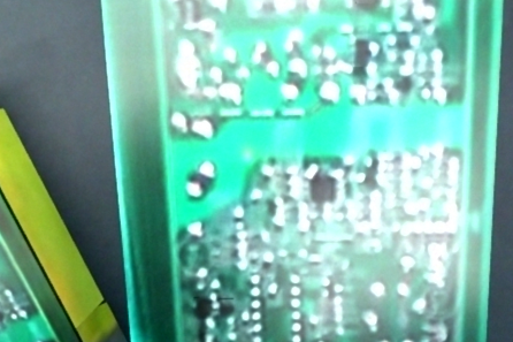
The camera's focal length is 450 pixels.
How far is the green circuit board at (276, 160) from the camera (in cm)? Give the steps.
Actual size ≈ 8.3 cm
Edges: (115, 160), (494, 160)
Apparent size = 494 − 115 = 379 px
Distance from the camera = focal length × actual size / apparent size = 450 × 8.3 / 379 = 9.9 cm
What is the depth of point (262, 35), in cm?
9.5
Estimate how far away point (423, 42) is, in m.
0.095
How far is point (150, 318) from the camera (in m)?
0.105
